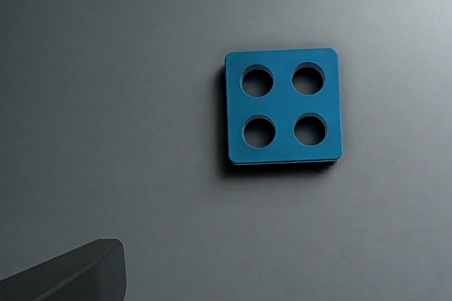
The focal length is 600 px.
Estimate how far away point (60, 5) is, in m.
0.245
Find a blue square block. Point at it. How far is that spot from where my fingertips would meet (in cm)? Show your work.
Where the fingertips would meet: pixel (295, 269), depth: about 10.9 cm
Blue square block: pixel (283, 112), depth: about 23.3 cm
Ahead = object depth - fingertip depth = 23.3 - 10.9 = 12.4 cm
Right of the fingertips: about -0.3 cm
Down from the fingertips: about -4.0 cm
Total distance = sqrt(ahead^2 + right^2 + down^2) = sqrt(12.4^2 + (-0.3)^2 + (-4.0)^2) = 13.0 cm
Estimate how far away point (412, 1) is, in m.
0.245
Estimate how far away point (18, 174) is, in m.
0.241
